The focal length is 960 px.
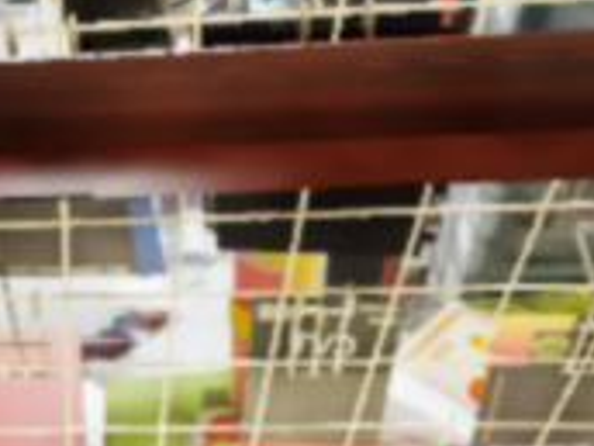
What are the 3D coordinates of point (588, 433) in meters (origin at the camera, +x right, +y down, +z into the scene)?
(0.150, 0.112, 0.541)

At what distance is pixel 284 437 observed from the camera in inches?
20.57

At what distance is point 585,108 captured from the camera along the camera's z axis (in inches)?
14.56

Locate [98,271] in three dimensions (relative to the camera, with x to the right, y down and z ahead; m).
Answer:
(-0.091, 0.022, 0.432)

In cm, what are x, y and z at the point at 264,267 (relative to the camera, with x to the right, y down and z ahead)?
(-2.2, 2.9, 62.2)

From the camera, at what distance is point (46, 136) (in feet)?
1.137

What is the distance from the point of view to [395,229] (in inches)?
16.73

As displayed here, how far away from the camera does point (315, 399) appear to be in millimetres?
503

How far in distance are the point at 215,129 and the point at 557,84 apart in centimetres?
11.9

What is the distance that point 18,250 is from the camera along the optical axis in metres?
0.419

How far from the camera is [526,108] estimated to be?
1.202ft

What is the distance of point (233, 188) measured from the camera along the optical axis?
0.344m

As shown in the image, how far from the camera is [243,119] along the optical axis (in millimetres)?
353
